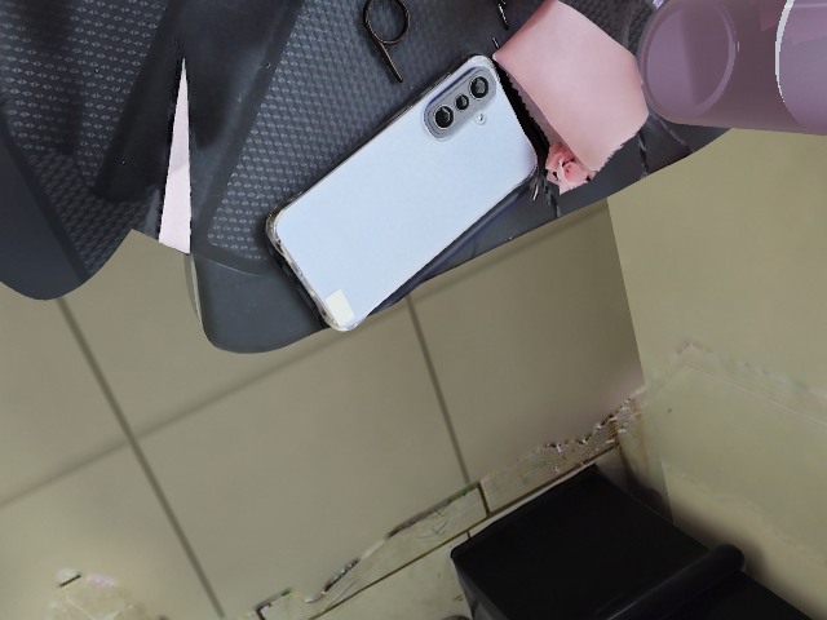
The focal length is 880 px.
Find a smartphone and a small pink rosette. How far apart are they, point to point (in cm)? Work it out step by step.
Smartphone: pixel (341, 221), depth ≈ 51.8 cm
Small pink rosette: pixel (557, 155), depth ≈ 55.9 cm
Difference in the image plane ≈ 14.2 cm
Depth difference = 55.9 - 51.8 = 4.1 cm
Total distance = √(difference in the image plane² + depth difference²) = √(14.2² + 4.1²) = 14.8 cm
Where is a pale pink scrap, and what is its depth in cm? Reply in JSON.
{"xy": [176, 186], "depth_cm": 47.9}
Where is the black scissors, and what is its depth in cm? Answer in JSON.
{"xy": [389, 43], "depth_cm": 50.8}
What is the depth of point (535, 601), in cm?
140.2
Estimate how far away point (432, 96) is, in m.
0.522
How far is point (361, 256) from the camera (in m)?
0.529
